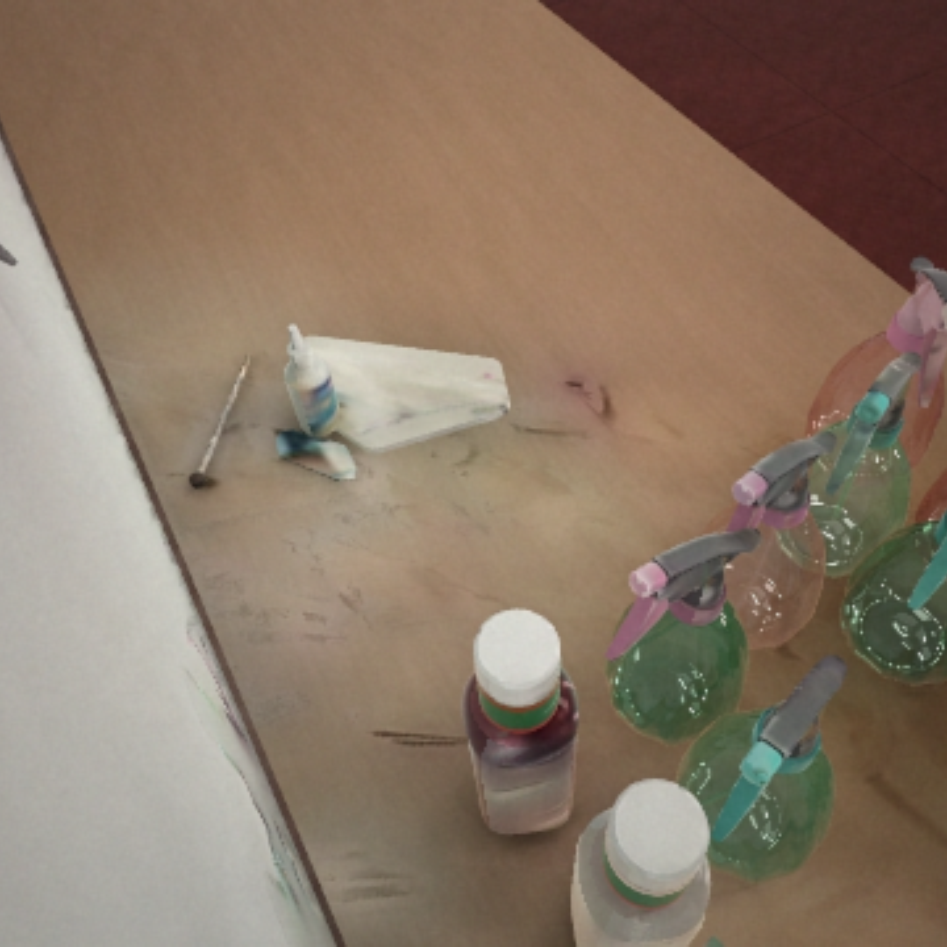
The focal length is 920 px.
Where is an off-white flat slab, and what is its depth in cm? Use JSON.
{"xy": [385, 409], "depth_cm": 76.2}
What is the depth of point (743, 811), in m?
0.426
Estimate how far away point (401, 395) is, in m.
0.770
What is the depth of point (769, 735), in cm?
40.1
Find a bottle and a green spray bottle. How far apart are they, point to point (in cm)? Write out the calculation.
Bottle: at (524, 801), depth ≈ 51.0 cm
Green spray bottle: at (929, 603), depth ≈ 54.3 cm
Difference in the image plane ≈ 26.2 cm
Depth difference = 54.3 - 51.0 = 3.3 cm
Total distance = √(difference in the image plane² + depth difference²) = √(26.2² + 3.3²) = 26.4 cm
